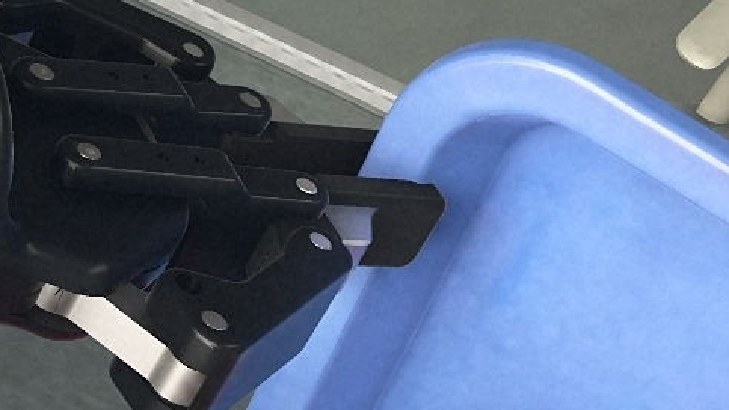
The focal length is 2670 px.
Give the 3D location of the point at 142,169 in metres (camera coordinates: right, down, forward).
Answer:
(-0.045, -0.007, 0.543)

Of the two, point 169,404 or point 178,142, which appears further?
point 178,142

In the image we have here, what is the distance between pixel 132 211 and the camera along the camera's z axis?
54.1 centimetres

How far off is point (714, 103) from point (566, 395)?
1.087 m

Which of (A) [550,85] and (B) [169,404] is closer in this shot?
(B) [169,404]

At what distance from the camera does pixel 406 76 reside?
250.0cm

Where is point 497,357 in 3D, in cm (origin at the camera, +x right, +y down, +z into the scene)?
(3.2, 3.7, 64.6)

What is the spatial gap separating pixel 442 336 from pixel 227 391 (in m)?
0.129

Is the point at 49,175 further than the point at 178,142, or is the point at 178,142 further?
the point at 178,142

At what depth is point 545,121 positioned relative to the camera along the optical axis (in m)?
0.605

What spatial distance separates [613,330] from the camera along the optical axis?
62.8 cm

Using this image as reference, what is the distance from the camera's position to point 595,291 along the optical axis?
626mm

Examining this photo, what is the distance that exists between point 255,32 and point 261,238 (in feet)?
1.784

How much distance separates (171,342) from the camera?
0.521 metres

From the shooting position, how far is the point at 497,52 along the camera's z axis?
581 millimetres

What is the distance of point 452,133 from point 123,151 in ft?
0.279

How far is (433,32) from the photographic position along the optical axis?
257.6 centimetres

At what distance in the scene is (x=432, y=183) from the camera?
1.993 feet

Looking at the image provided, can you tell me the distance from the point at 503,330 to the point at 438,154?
61 mm

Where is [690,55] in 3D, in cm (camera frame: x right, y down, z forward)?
(16.8, -7.7, 136.9)
